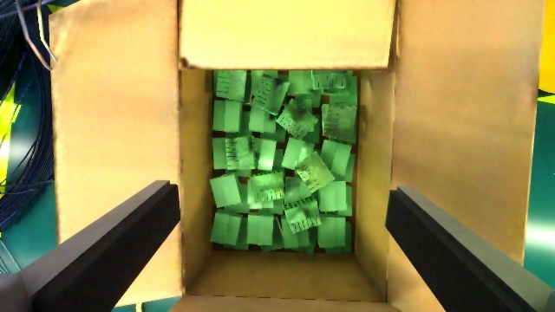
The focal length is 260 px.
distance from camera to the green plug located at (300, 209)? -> It's 20cm away.
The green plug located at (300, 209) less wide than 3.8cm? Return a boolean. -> true
